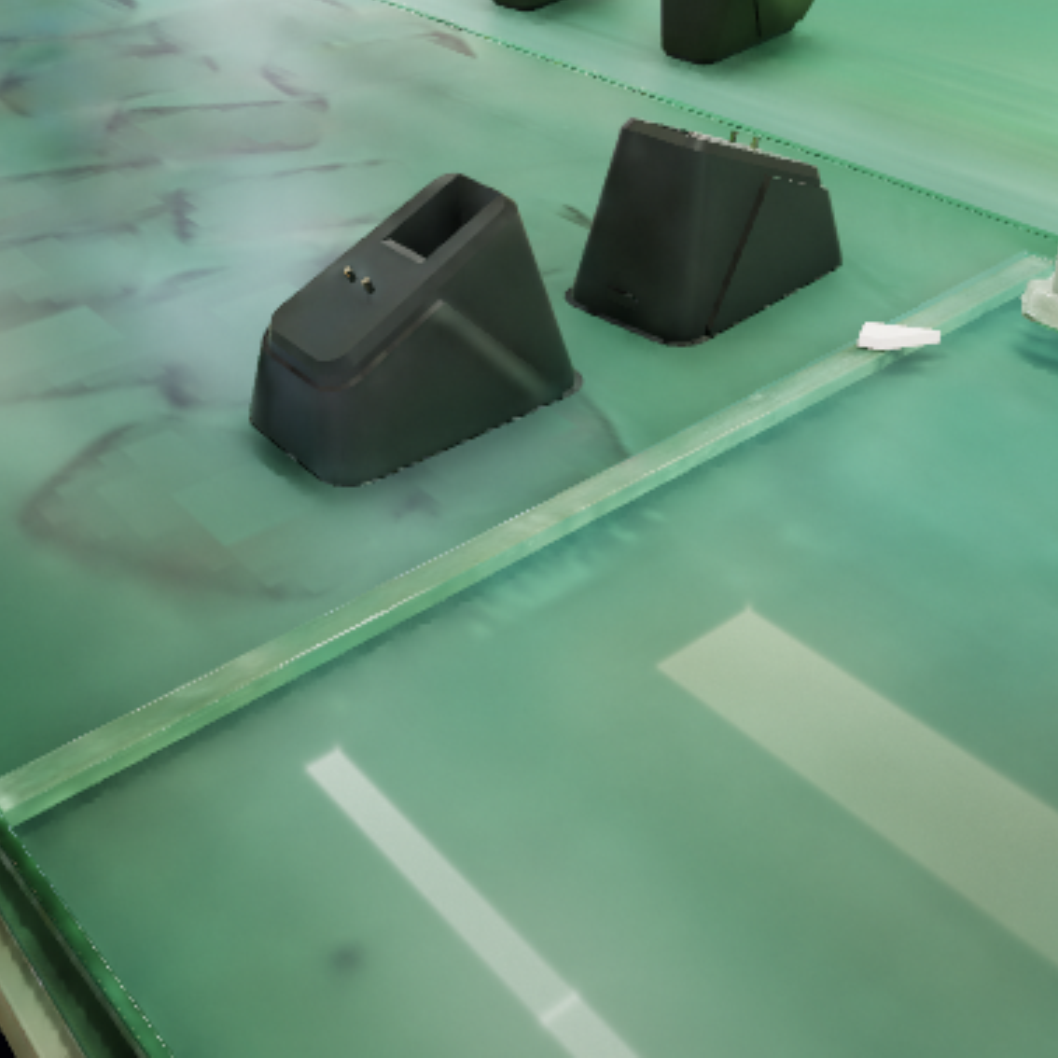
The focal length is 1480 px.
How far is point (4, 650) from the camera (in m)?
0.26
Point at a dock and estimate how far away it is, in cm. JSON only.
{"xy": [720, 208], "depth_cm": 33.9}
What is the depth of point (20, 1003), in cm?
19.6
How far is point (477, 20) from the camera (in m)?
0.61
